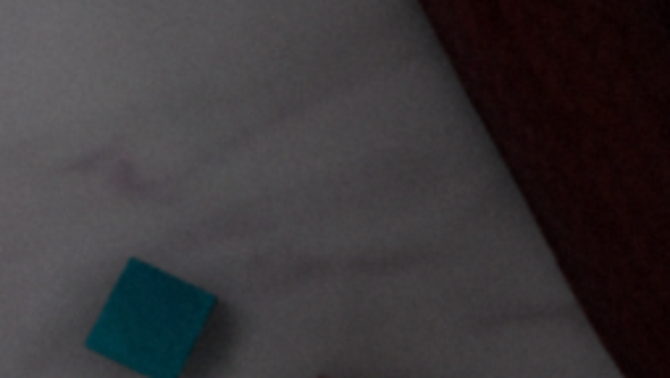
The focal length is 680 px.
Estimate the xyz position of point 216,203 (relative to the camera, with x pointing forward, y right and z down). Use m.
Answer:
(0.317, -0.056, 0.007)

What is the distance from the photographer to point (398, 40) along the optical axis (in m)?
0.340

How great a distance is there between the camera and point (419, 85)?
33.8 cm

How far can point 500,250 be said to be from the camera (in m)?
0.329

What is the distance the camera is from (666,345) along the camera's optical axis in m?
0.281

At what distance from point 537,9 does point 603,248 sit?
0.102 m

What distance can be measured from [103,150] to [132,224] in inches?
1.50

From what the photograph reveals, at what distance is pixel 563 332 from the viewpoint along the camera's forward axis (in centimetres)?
32.7

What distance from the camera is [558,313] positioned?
32.8cm

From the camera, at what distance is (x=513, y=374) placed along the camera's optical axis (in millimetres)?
321

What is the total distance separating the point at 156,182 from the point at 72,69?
7.1 centimetres

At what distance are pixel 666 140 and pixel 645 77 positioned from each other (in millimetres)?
20

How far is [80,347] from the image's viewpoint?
0.300 meters

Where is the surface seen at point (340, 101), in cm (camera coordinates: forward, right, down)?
(33.2, 0.2, -4.3)
